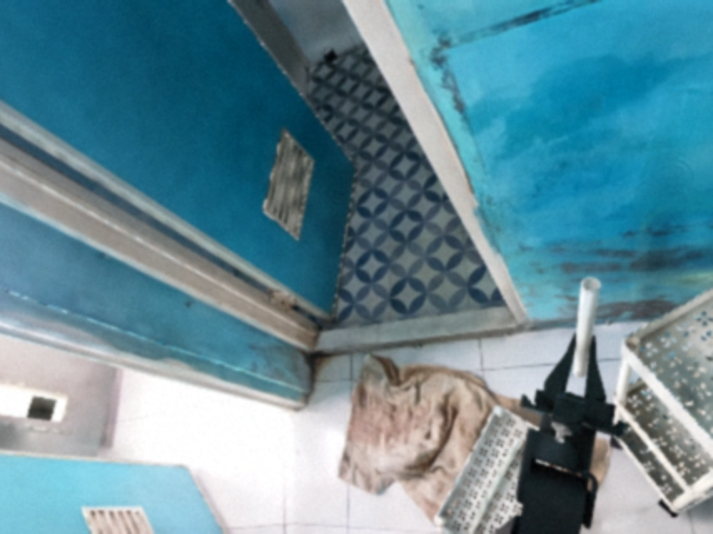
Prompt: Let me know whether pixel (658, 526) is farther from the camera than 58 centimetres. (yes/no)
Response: yes

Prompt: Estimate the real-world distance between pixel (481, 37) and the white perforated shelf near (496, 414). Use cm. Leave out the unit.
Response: 98.0

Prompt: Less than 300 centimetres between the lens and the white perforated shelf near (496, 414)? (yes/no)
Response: yes

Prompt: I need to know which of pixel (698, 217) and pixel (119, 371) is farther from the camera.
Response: pixel (119, 371)

